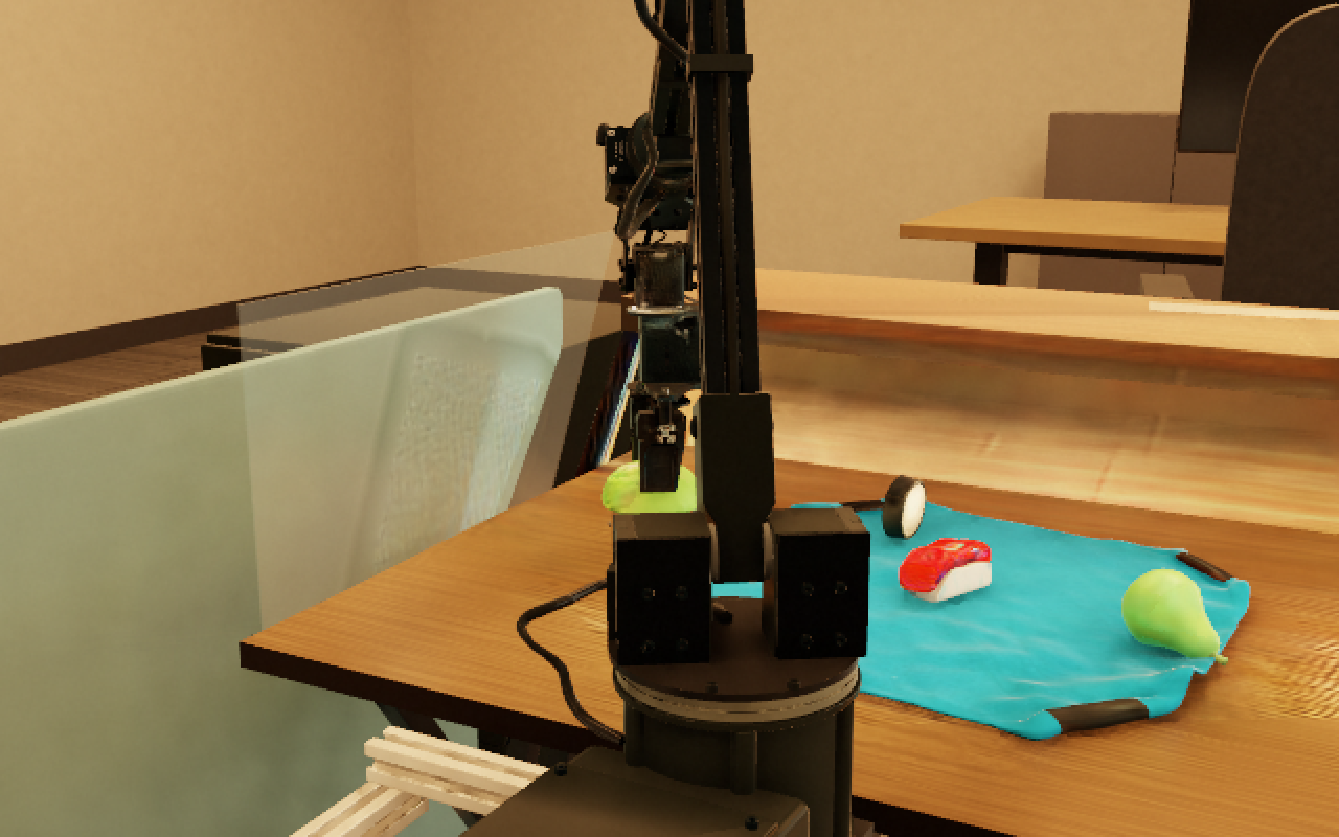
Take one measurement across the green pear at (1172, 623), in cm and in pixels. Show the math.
Physical size: about 3.7 cm
Edge pixels: (1136, 639), (1205, 610)
Size in pixels = sqrt((1205 - 1136)^2 + (639 - 610)^2) = 75 px
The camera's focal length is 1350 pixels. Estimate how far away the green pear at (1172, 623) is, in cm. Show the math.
Depth = focal length * physical size / size in pixels = 1350 * 3.7 / 75 = 66.6 cm
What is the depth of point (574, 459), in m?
1.67
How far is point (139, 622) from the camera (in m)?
0.92
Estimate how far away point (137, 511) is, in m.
0.91
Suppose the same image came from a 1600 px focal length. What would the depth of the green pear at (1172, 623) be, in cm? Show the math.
Depth = focal length * physical size / size in pixels = 1600 * 3.7 / 75 = 78.9 cm
